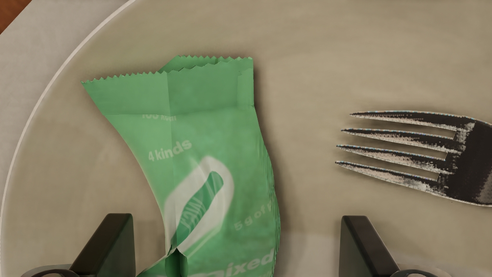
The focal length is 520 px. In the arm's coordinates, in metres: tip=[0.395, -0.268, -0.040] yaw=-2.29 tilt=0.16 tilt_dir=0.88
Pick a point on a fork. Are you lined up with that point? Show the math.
Fork: at (472, 179)
Where the gripper would land: (240, 233)
Offset right in the image ≈ 0.069 m
Offset up in the image ≈ 0.017 m
Image right, in the arm's axes = (cos(yaw), sin(yaw)) = (cos(-2.29), sin(-2.29)) = (-0.659, -0.752)
Image up, in the arm's axes = (-sin(yaw), cos(yaw)) = (0.752, -0.659)
Move = offset right × image right + offset up × image up = 0.069 × (-0.659, -0.752) + 0.017 × (0.752, -0.659) = (-0.033, -0.063) m
New position = tip + move = (0.395, -0.268) + (-0.033, -0.063) = (0.362, -0.331) m
Distance to move = √((-0.033)² + (-0.063)²) = 0.071 m
Lined up (within 0.02 m)? 0.071 ≥ 0.02, so no
